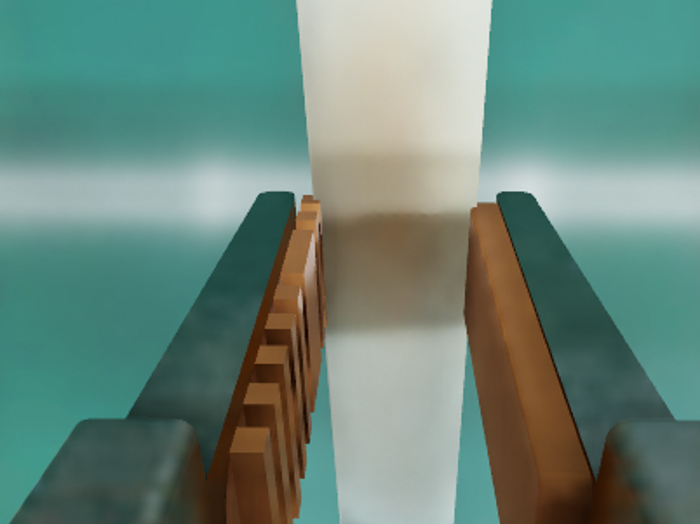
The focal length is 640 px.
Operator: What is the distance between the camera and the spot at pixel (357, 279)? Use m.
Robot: 0.073 m
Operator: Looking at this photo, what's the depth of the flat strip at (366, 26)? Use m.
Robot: 0.059 m
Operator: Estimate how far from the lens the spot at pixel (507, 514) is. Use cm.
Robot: 4.7 cm
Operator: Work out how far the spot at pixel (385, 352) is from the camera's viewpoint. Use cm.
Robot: 7.8 cm
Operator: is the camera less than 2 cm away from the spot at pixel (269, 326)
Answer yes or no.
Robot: no
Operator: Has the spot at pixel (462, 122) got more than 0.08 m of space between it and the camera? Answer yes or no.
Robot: no
